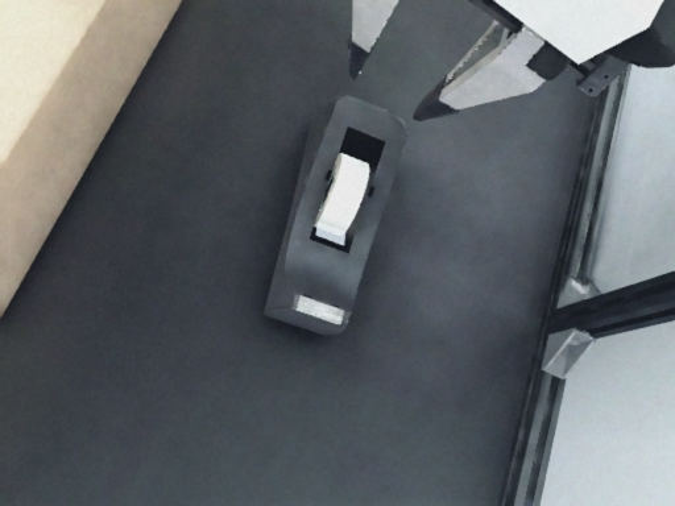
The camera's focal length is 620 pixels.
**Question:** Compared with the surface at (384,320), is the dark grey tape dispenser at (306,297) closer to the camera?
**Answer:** yes

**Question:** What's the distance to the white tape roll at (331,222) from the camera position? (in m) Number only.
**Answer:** 0.381

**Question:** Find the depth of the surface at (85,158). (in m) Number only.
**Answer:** 0.378

